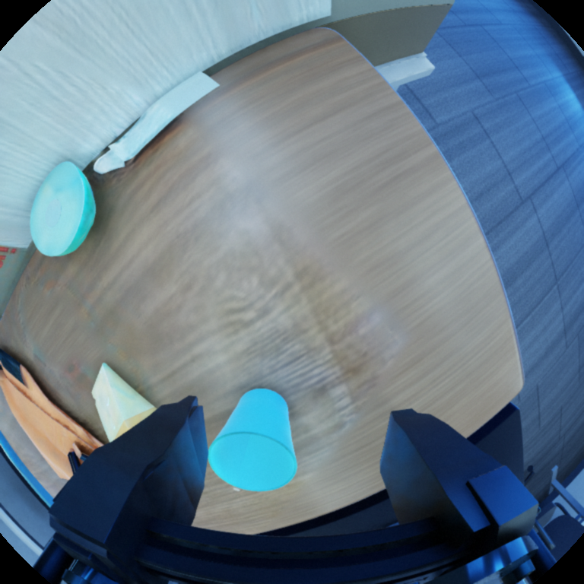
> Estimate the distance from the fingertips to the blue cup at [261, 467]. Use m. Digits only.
0.080
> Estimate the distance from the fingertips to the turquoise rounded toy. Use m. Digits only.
0.159
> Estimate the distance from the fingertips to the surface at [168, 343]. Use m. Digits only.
0.116
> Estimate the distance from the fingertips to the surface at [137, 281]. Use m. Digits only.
0.135
